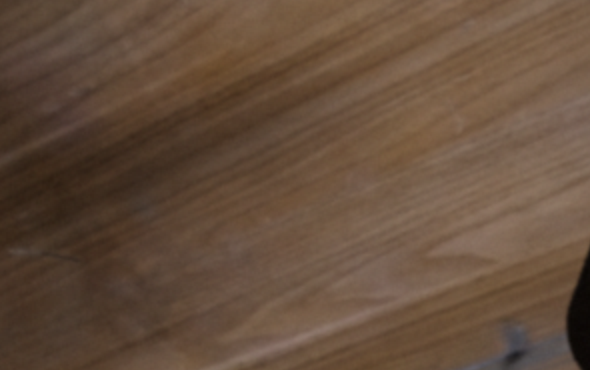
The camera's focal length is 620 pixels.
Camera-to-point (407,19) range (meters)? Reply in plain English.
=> About 0.283 m from the camera.
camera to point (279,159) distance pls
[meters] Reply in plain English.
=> About 0.312 m.
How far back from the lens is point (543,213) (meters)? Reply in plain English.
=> Roughly 0.342 m from the viewpoint.
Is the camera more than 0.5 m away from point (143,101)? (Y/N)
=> N
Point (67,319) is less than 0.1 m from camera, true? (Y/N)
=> N
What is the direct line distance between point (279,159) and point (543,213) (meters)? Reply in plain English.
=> I get 0.143 m.
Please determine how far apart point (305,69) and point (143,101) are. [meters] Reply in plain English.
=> roughly 0.077 m
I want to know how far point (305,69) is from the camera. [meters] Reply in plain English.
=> It's 0.290 m away.
